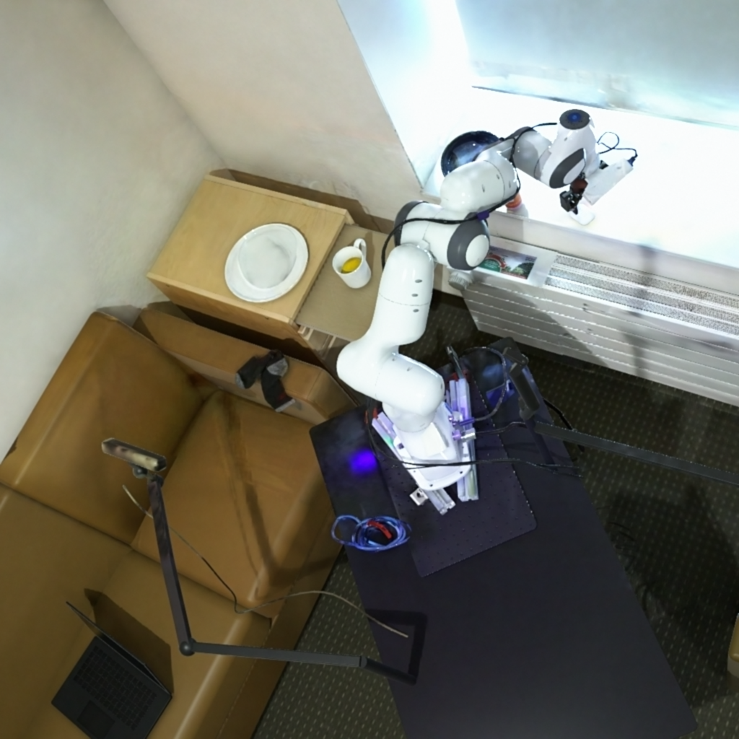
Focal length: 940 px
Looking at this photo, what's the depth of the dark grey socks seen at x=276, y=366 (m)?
2.63
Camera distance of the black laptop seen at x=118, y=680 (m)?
2.67
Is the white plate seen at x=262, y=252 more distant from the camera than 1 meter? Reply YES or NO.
YES.
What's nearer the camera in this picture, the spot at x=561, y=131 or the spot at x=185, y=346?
spot at x=561, y=131
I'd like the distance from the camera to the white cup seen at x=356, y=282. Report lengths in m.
2.66
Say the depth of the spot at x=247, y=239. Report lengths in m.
2.84
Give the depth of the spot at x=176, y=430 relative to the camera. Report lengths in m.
2.92
